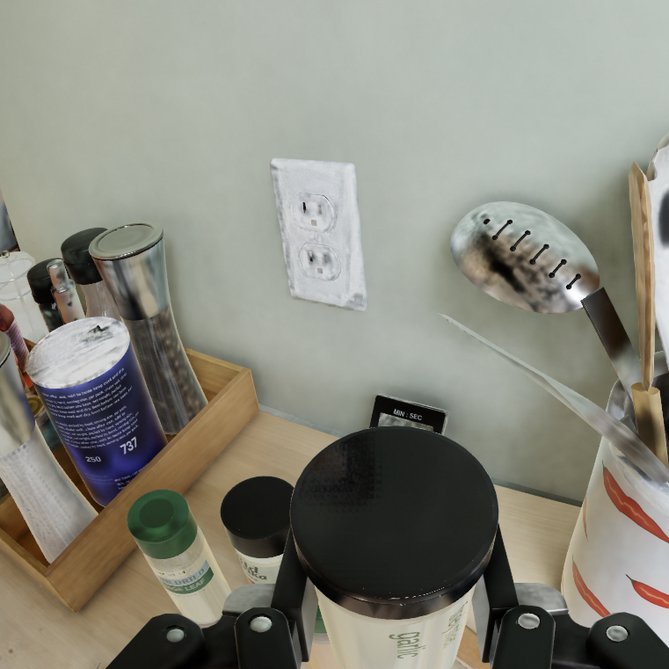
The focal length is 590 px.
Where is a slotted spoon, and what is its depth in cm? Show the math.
Position in the image: (488, 241)
Edge pixels: (467, 214), (630, 341)
Size in the image = √((630 − 467)² + (341 − 214)²) = 207 px
Physical size ≈ 11.5 cm
Distance from the camera = focal length × physical size / size in the image = 590 × 11.5 / 207 = 32.8 cm
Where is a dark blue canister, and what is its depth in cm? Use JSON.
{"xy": [100, 413], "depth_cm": 38.4}
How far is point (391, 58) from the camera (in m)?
0.327
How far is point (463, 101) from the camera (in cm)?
32.3
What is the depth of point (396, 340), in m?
0.444
